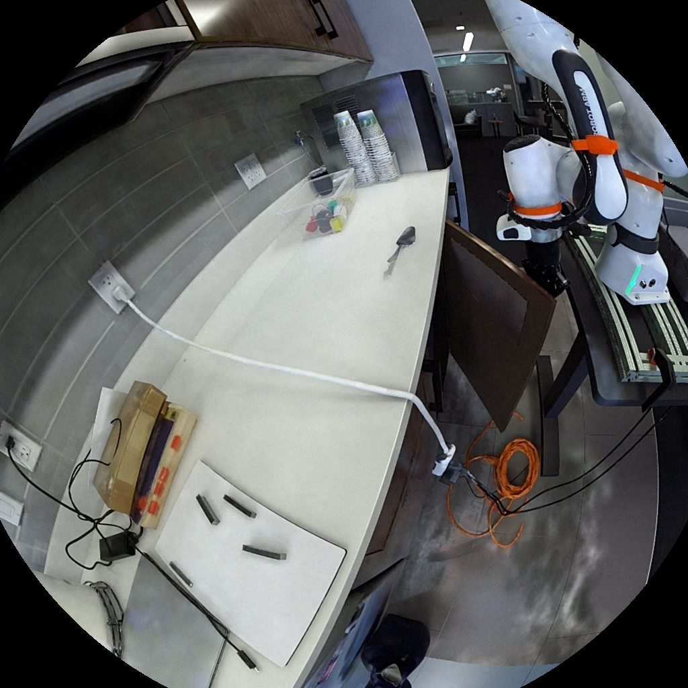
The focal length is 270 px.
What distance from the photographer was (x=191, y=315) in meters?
0.638

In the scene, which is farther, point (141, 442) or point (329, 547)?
point (141, 442)

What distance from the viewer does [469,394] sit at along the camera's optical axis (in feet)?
3.824

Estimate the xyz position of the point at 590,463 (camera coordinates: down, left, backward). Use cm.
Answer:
(51.5, -106.7, -71.2)

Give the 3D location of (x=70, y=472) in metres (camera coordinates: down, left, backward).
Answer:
(0.295, 0.627, -0.324)

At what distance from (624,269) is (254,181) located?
3.559 ft

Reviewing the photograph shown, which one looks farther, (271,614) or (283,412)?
(283,412)

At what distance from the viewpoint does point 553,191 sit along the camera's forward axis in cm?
28.2

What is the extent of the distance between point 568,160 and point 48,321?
981mm

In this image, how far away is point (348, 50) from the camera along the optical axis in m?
0.603

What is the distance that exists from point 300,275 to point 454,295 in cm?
56.2

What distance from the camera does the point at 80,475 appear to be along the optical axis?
338 millimetres

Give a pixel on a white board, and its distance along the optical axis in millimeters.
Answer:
(254,604), 204 millimeters

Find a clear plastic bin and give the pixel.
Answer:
(310,205)

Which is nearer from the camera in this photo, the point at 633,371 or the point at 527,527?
the point at 633,371

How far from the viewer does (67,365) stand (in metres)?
0.349

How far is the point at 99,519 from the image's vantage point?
0.294 metres

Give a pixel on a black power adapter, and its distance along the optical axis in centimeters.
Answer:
[128, 540], 28.4 centimeters

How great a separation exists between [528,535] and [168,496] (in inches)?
46.52

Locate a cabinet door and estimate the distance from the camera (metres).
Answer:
[512,328], 0.586 metres

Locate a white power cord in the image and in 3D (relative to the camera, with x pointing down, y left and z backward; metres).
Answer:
[117,293], at (-0.112, 0.508, -0.439)

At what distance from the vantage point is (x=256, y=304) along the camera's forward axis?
0.632 meters
